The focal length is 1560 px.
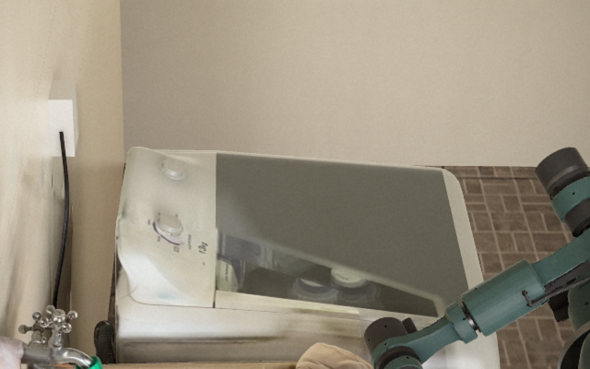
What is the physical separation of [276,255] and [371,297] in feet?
0.61

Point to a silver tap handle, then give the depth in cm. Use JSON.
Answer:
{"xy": [57, 317], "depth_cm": 199.9}

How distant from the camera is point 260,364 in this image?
243.0 centimetres

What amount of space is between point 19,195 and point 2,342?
296mm

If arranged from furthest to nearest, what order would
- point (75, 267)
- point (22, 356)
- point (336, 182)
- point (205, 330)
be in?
point (75, 267) > point (336, 182) > point (205, 330) > point (22, 356)

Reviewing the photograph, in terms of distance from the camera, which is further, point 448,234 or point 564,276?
point 448,234

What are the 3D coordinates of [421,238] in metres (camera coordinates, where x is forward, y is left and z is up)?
(2.745, -0.223, -0.095)

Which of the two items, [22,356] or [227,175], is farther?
[227,175]

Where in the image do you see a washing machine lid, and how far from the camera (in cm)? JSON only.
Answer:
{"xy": [333, 236], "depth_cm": 271.8}

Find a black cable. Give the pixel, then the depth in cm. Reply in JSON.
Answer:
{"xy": [57, 280], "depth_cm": 266.7}

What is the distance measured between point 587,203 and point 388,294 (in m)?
0.77

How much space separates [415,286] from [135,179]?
0.52 m

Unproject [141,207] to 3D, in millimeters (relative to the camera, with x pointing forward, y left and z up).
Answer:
(2648, 260, -38)

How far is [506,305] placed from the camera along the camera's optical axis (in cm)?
184.9

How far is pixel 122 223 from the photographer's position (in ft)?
8.51

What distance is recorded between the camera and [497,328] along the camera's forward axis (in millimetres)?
1866

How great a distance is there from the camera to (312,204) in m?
2.80

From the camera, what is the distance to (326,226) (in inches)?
108.01

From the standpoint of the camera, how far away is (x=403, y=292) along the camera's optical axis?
2.60 metres

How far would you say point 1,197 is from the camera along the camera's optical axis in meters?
2.06
